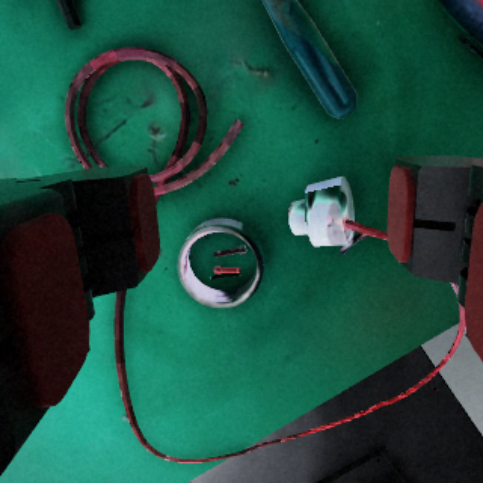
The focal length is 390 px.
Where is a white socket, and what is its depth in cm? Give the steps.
Position in the image: (308, 215)
Edge pixels: (292, 232), (354, 208)
Apparent size = √((354 − 292)² + (232 − 208)²) = 66 px
Actual size ≈ 3.7 cm
Distance = focal length × actual size / apparent size = 390 × 3.7 / 66 = 21.9 cm
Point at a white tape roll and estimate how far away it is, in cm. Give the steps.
Position in the image: (245, 292)
Edge pixels: (220, 219), (220, 307)
Apparent size = 307 − 219 = 88 px
Actual size ≈ 5.3 cm
Distance = focal length × actual size / apparent size = 390 × 5.3 / 88 = 23.5 cm
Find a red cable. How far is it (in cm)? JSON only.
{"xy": [110, 56], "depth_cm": 20.2}
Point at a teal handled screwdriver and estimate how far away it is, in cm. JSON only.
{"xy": [305, 43], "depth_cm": 19.4}
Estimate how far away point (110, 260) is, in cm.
12.8
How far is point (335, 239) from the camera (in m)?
0.203
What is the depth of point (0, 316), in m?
0.061
